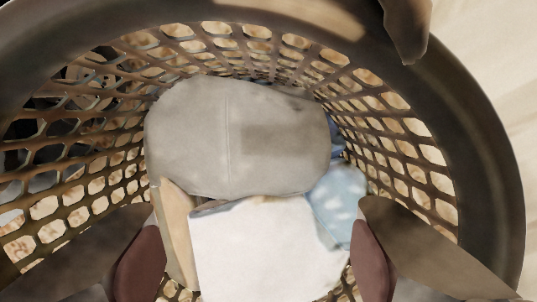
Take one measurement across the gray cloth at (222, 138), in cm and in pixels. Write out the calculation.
Actual size ~ 26.3 cm
Endpoints: (143, 128), (331, 152)
Size in pixels = sqrt((331 - 143)**2 + (152 - 128)**2) = 190 px
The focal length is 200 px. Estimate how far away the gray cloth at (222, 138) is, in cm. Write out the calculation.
Distance from the camera = focal length * actual size / size in pixels = 200 * 26.3 / 190 = 27.7 cm
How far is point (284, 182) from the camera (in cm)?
29.4
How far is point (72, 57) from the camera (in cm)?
13.7
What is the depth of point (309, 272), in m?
0.30
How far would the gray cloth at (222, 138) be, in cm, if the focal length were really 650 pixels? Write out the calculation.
Distance from the camera = focal length * actual size / size in pixels = 650 * 26.3 / 190 = 90.0 cm
